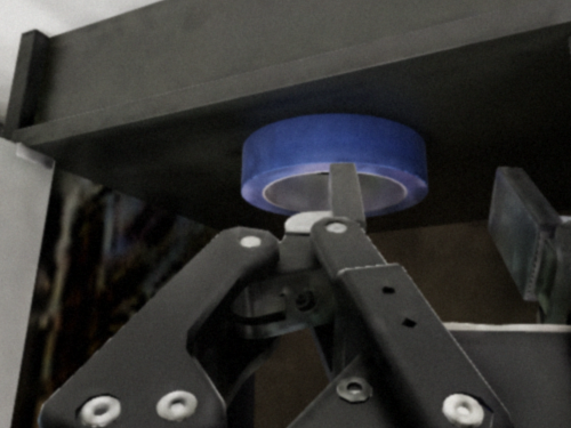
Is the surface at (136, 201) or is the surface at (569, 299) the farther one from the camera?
The surface at (136, 201).
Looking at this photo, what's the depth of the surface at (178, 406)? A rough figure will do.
3 inches.
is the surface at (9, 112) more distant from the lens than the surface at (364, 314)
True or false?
True.
